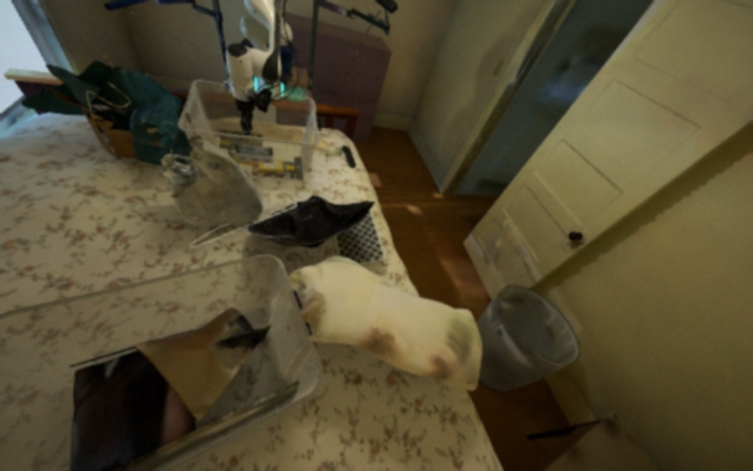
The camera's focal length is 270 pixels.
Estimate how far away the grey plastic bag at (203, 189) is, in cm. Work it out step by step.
Real size ~ 27.9 cm
Edges: (176, 205), (242, 167)
Size in pixels = sqrt((242 - 176)**2 + (205 - 167)**2) = 76 px
Distance = focal length * real size / size in pixels = 270 * 27.9 / 76 = 99.1 cm
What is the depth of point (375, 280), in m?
0.92
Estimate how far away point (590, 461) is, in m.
1.05
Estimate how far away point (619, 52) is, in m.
1.40
